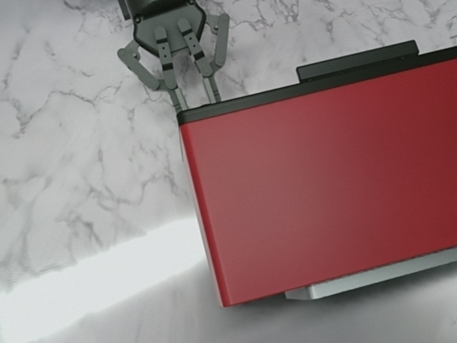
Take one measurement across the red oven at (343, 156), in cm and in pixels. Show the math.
Physical size: about 21.6 cm
Edges: (320, 61), (374, 282)
Size in the image = sqrt((374 - 320)^2 + (282 - 61)^2) = 228 px
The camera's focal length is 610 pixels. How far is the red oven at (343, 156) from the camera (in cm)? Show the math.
Distance from the camera = focal length * physical size / size in the image = 610 * 21.6 / 228 = 57.8 cm
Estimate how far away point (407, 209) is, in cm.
54.6
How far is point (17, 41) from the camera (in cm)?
80.3
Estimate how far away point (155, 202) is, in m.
0.734
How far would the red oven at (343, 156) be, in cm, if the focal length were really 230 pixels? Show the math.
Distance from the camera = focal length * physical size / size in the image = 230 * 21.6 / 228 = 21.8 cm
